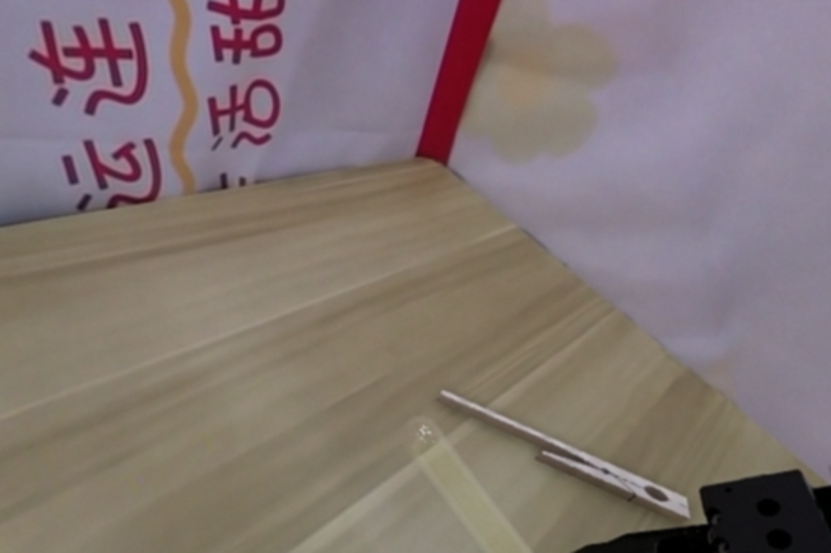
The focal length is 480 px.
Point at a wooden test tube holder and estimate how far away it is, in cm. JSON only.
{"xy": [604, 478], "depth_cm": 31.8}
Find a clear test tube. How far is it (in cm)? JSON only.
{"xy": [452, 491], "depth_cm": 16.1}
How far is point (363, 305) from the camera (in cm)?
38.5
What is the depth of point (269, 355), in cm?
32.4
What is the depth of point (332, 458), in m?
0.285
